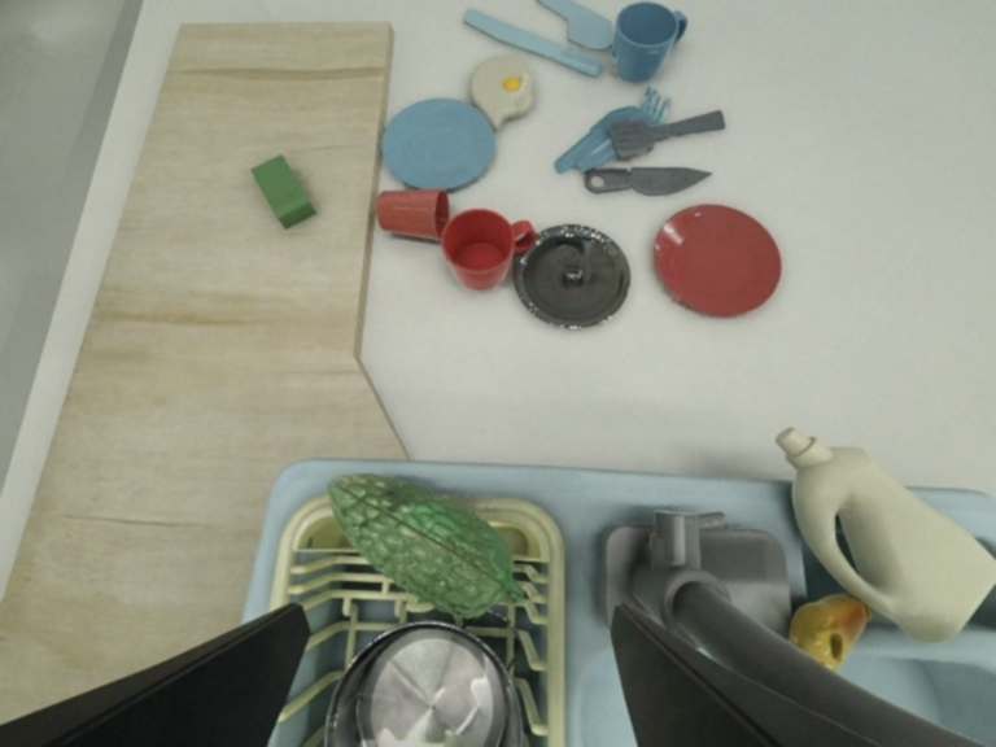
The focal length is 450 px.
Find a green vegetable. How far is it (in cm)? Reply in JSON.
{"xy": [435, 571], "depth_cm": 18.4}
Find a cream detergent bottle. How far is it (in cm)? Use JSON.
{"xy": [895, 559], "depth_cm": 20.1}
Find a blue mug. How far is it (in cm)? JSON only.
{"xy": [642, 26], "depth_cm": 43.9}
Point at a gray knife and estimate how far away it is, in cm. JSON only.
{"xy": [682, 179], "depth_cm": 40.8}
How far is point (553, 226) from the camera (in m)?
0.400
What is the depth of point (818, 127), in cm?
42.6
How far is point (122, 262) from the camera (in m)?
0.383
